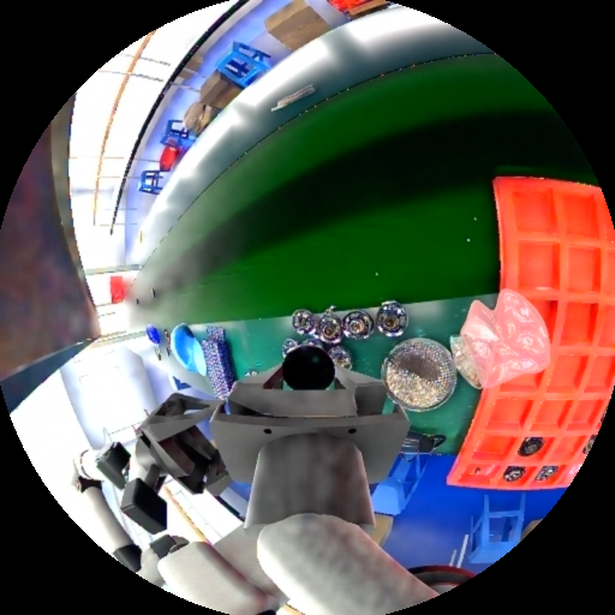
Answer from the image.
How far back from the lens is the spot at pixel (461, 123), in cm? Tell me briefly.
18.0 centimeters from the camera.
How far back from the lens is the spot at pixel (389, 204), in cm? Tell me briefly.
28.3 centimeters from the camera.
How far back from the lens is the light blue cap seen at (183, 335), in cm? Tell me briefly.
70.9 centimeters from the camera.
How far back from the lens is the spot at pixel (199, 260), in cm? Tell me briefly.
62.0 centimeters from the camera.
How far back from the lens is the translucent pink plastic bag seen at (526, 350), in cm? Tell me briefly.
14.6 centimeters from the camera.
How far back from the lens is the spot at pixel (326, 178), in cm? Tell me briefly.
33.3 centimeters from the camera.
distance camera the spot at pixel (427, 347)
I need it in cm. Tell me briefly.
Its depth is about 28.0 centimeters.
What's the camera's distance to the spot at pixel (353, 380), in cm? Tell me briefly.
12.8 centimeters.
